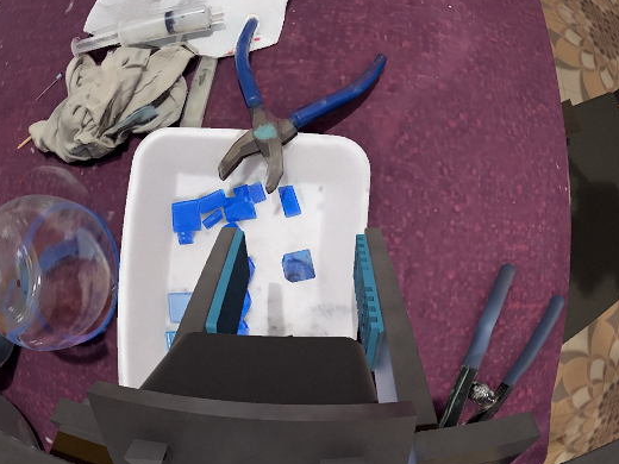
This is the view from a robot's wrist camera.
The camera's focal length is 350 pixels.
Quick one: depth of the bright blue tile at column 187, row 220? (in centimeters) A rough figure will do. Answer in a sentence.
The range from the camera to the bright blue tile at column 187, row 220 is 22 centimeters.
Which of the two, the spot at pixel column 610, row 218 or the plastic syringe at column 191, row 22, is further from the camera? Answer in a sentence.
Comparing the spot at pixel column 610, row 218 with the plastic syringe at column 191, row 22, the object at greater depth is the spot at pixel column 610, row 218.
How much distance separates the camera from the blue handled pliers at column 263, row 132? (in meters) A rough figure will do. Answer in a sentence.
The camera is separated from the blue handled pliers at column 263, row 132 by 0.20 meters.
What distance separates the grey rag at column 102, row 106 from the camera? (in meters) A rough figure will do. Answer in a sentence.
From where the picture was taken, the grey rag at column 102, row 106 is about 0.20 meters away.
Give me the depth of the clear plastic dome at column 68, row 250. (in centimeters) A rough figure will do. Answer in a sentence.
Looking through the camera, the clear plastic dome at column 68, row 250 is about 18 centimeters away.
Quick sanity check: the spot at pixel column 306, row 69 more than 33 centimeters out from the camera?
No.
